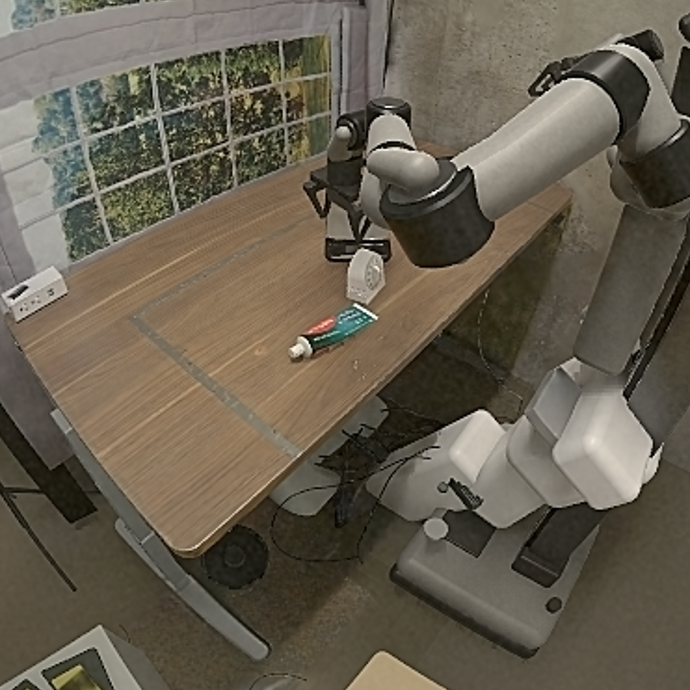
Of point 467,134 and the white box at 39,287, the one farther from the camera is point 467,134.
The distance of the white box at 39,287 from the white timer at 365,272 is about 685 millimetres.
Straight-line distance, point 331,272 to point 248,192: 470 millimetres.
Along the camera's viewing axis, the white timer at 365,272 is 885 millimetres out.
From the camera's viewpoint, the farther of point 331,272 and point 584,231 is point 584,231.
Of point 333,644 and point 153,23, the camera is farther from point 333,644.
